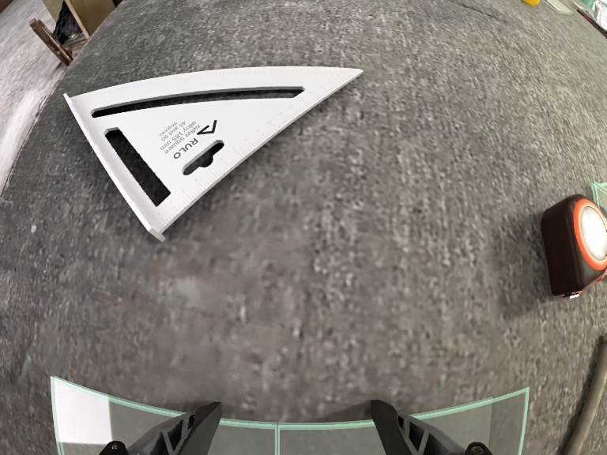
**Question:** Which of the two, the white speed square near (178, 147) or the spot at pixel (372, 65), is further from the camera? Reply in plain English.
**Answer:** The spot at pixel (372, 65) lies farther out.

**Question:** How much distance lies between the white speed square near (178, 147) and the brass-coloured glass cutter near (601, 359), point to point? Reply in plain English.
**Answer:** Approximately 14.0 inches.

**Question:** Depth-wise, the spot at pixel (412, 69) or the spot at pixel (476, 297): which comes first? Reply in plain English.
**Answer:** It looks like the spot at pixel (476, 297) is nearer.

